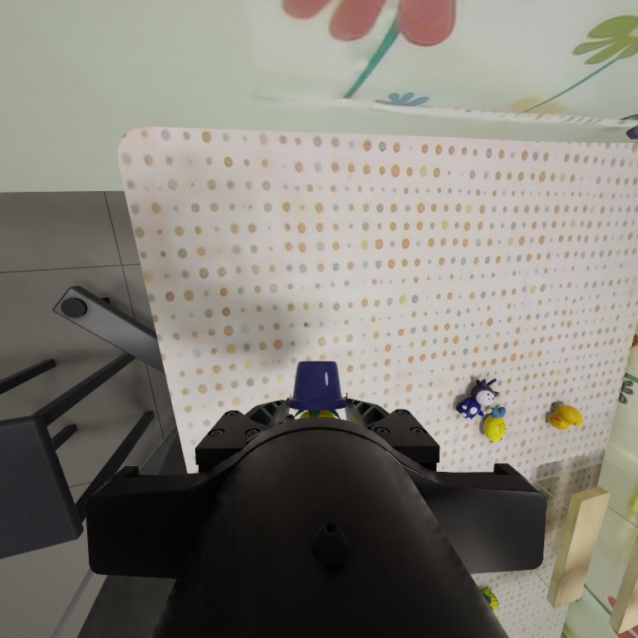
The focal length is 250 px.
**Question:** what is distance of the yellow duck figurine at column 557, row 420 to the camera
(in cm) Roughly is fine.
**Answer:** 35 centimetres.

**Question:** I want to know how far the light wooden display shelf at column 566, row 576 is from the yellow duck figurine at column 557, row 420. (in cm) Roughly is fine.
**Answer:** 23 centimetres.

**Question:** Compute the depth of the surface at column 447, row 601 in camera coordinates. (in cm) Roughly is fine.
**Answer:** 3 centimetres.

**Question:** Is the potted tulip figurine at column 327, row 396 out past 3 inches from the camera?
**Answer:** Yes.

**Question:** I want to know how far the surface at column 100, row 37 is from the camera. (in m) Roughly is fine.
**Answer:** 0.15 metres.

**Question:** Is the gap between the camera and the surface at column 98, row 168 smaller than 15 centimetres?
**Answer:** No.

